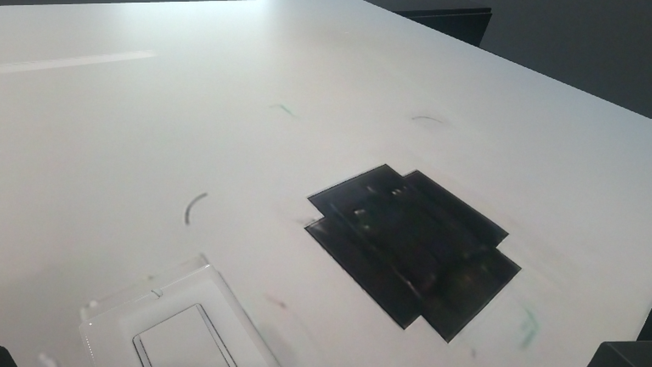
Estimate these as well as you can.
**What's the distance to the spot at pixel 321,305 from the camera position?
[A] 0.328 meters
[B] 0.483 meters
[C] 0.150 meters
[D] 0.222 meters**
D

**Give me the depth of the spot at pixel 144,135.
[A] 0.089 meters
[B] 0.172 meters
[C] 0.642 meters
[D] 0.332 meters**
D

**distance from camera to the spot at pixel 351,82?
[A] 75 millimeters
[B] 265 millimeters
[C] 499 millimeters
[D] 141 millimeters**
C

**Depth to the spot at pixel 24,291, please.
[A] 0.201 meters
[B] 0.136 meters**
A

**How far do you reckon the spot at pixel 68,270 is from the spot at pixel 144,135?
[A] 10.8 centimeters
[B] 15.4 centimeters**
B

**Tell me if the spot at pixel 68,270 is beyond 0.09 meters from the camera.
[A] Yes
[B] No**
A

